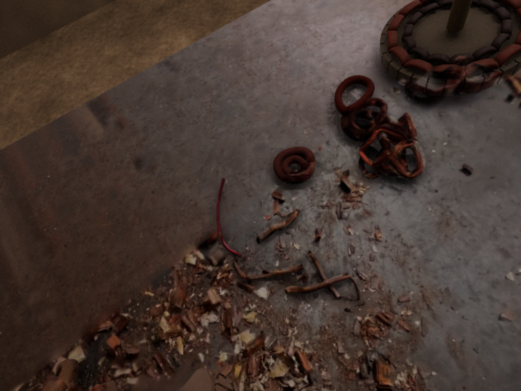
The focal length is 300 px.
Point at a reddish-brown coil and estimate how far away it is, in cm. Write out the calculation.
Pixel: (307, 174)
Edge pixels: (273, 169), (315, 162)
Apparent size = √((315 - 273)² + (169 - 162)²) = 43 px
Actual size ≈ 4.6 cm
Distance from the camera = focal length × actual size / apparent size = 300 × 4.6 / 43 = 32.1 cm
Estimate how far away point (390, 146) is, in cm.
31.5
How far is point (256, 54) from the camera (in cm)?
41.1
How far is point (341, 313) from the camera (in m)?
0.27
